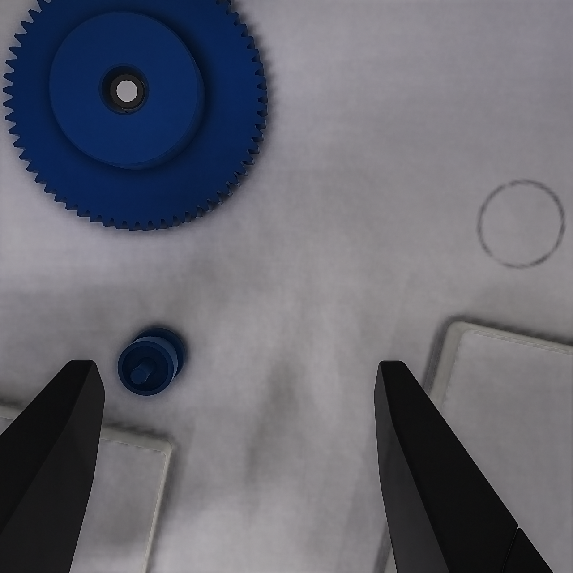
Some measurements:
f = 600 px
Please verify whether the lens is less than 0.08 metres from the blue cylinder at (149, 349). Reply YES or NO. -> NO.
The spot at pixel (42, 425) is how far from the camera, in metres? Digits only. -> 0.089
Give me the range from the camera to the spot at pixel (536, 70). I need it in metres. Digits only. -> 0.151
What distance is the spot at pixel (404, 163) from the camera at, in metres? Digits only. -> 0.154
